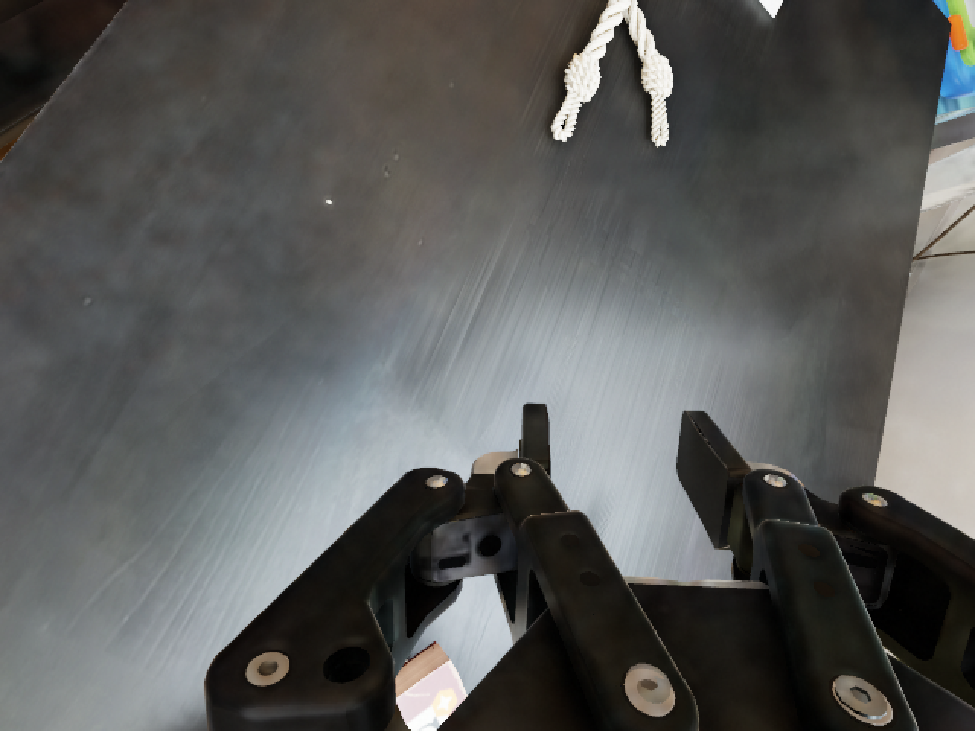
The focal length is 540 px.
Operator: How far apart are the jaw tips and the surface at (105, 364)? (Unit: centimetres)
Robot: Approximately 18.8 cm
